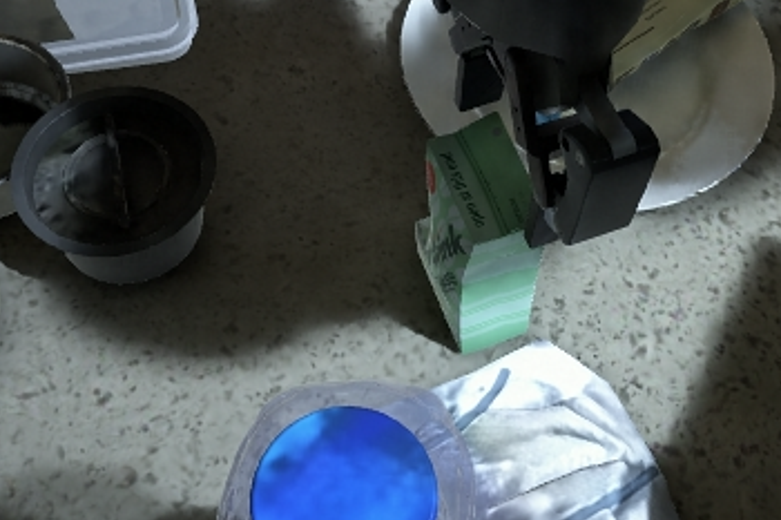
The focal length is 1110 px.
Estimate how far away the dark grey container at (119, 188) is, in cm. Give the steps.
True size ≈ 9.8 cm
Opposite edges: (26, 133), (202, 222)
Size in pixels = sqrt((202 - 26)^2 + (222 - 133)^2) = 197 px
Depth = focal length * true size / size in pixels = 1110 * 9.8 / 197 = 55.2 cm
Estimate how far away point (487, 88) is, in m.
0.498
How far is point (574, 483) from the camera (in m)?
0.493
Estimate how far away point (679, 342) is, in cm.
57.6
